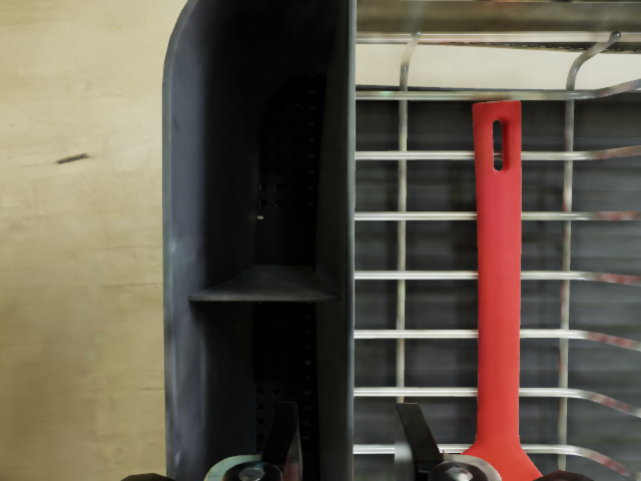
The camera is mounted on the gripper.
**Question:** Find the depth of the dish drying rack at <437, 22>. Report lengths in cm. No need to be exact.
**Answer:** 21 cm

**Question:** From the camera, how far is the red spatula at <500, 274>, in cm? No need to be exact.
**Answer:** 23 cm

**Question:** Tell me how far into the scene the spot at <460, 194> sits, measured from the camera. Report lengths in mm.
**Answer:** 260 mm

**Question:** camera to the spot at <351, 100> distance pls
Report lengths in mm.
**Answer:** 134 mm

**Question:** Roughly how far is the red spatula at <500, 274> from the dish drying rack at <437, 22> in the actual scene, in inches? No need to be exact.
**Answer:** 5 in

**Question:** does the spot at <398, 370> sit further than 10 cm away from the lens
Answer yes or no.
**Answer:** yes

